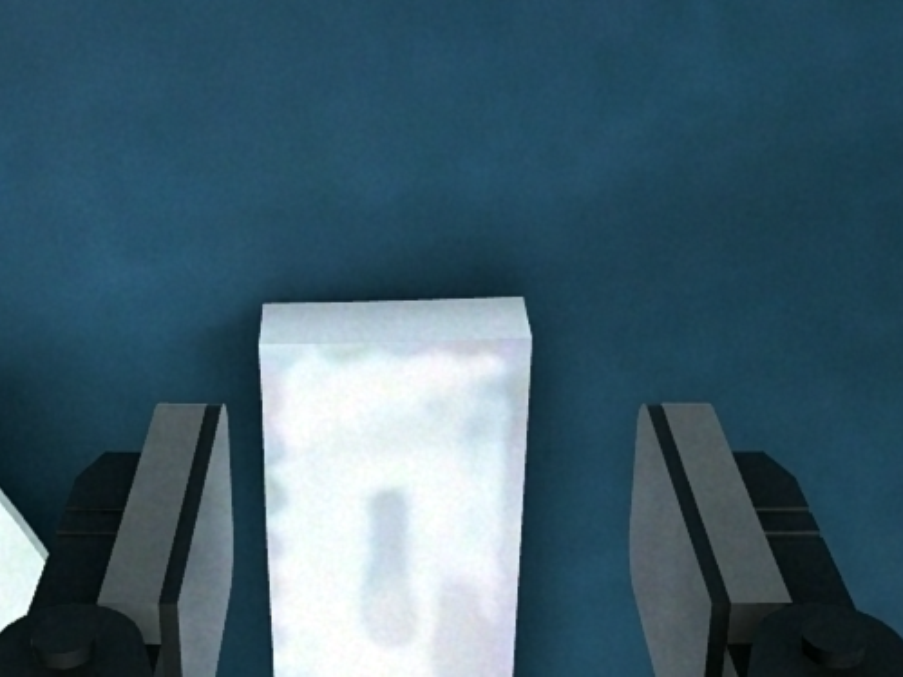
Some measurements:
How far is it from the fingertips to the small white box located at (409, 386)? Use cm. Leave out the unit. 2.4
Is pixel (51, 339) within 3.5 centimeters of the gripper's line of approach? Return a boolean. false
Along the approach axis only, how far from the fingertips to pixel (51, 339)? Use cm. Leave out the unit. 3.5
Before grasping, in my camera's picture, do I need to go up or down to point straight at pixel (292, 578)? down
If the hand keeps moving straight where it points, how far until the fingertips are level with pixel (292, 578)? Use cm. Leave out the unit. 2.4
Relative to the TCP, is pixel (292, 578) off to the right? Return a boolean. false
